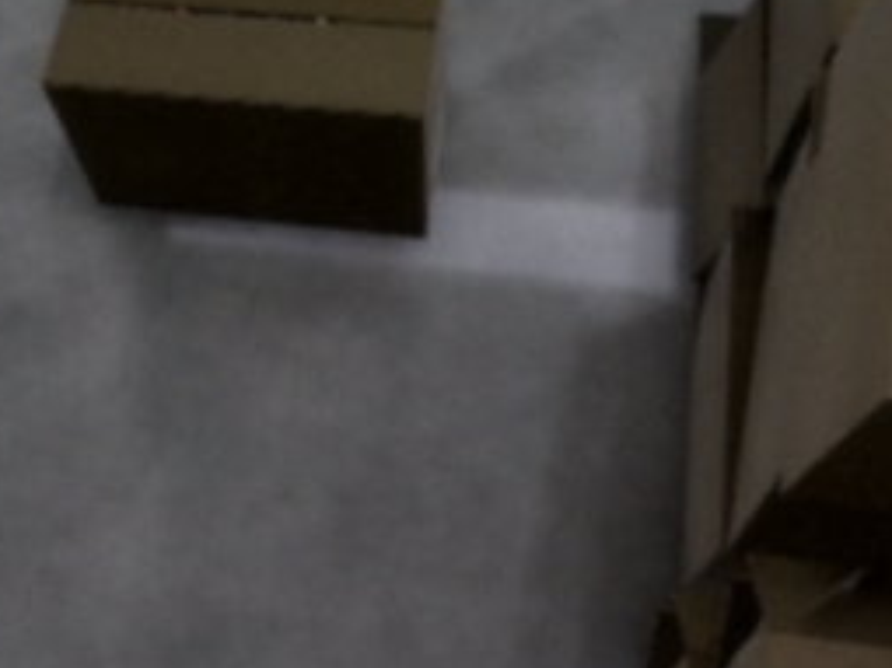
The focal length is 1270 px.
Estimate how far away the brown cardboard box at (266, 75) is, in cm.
58.9
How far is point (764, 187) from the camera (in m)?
0.541
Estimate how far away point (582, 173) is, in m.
0.663
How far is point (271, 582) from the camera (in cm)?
57.8
